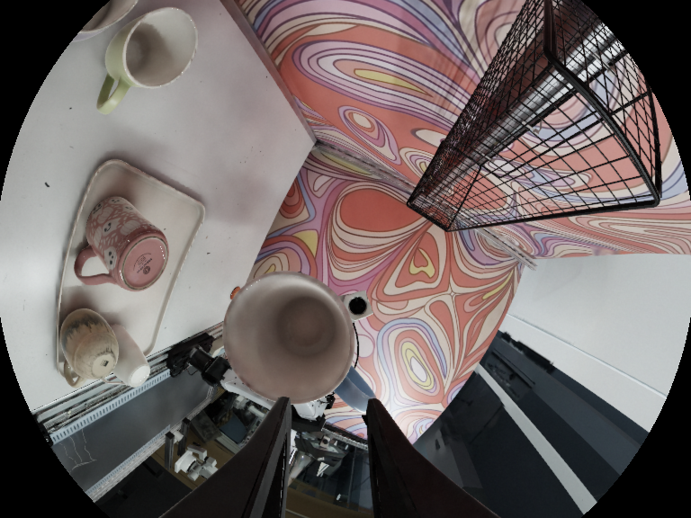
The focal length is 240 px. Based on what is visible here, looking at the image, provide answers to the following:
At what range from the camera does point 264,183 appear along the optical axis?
618mm

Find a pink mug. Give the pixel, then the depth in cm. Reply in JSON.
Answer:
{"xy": [148, 249], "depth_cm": 21.7}

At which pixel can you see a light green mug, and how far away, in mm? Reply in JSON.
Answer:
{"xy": [158, 67], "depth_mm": 150}

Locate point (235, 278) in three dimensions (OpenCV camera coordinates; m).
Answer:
(-0.356, 0.062, 0.723)

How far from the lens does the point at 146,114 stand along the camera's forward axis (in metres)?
0.204

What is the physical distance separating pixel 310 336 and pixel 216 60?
42.2 cm

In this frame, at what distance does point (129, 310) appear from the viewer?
32.0 cm

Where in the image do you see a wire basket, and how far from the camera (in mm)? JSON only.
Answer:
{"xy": [608, 209], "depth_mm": 73}

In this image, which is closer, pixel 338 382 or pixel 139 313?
pixel 338 382

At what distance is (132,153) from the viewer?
0.714 feet

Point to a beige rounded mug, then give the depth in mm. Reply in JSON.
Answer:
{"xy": [93, 348], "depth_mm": 181}

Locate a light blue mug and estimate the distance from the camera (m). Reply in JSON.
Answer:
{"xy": [309, 330], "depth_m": 0.227}

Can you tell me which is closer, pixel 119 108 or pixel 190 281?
pixel 119 108

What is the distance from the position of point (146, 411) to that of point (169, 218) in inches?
24.16

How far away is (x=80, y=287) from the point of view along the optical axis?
0.651 ft

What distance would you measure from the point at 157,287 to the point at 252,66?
46.7 cm

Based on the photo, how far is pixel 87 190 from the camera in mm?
162

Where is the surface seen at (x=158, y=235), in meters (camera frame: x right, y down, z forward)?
(-0.218, -0.028, 0.223)

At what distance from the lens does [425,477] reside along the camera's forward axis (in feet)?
0.134

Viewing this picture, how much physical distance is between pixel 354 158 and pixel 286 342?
72.4 centimetres

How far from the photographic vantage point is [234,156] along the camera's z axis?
1.441 feet
